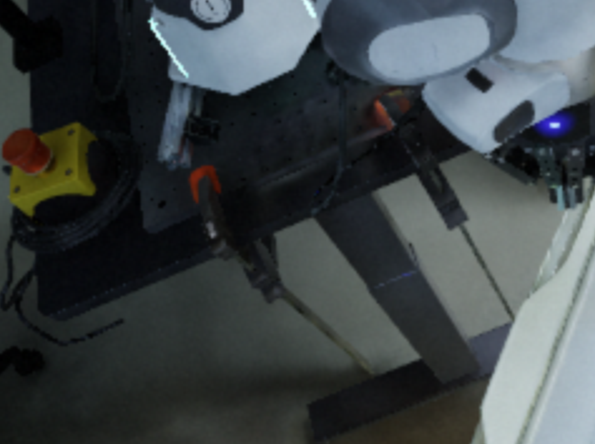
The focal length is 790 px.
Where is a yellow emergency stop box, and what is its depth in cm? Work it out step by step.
Location: (69, 164)
Endpoints: (10, 179), (115, 169)
Size in pixels = sqrt((115 - 10)^2 + (179 - 169)^2) = 105 px
Physical size ≈ 10.6 cm
Distance = focal length * physical size / size in pixels = 790 * 10.6 / 105 = 79.8 cm
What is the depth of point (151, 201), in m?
0.822
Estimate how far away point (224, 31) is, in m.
0.744
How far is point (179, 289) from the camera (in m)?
1.877
